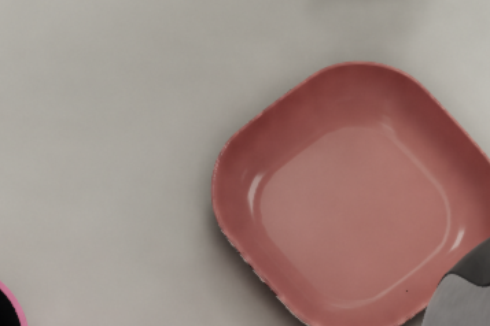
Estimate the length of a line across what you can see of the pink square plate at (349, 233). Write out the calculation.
True span ≈ 13.0 cm
Opposite edges: (262, 279), (451, 114)
Span in the image = √((451 - 262)² + (279 - 114)²) = 251 px
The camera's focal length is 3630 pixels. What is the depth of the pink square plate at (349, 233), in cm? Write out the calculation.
Depth = focal length · true span / span in the image = 3630 · 13.0 / 251 = 188.0 cm
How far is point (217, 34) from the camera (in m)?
1.87
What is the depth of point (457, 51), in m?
1.87
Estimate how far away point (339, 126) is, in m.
1.85
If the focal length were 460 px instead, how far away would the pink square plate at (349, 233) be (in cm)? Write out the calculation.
Depth = focal length · true span / span in the image = 460 · 13.0 / 251 = 23.8 cm
